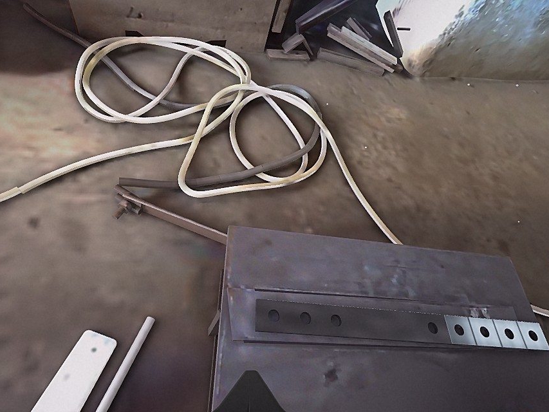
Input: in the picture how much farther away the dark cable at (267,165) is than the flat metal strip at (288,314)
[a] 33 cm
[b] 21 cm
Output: [b]
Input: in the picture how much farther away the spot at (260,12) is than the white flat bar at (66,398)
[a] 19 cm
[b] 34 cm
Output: [b]
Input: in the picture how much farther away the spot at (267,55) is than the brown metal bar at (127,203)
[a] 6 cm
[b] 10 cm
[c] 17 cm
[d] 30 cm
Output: [d]
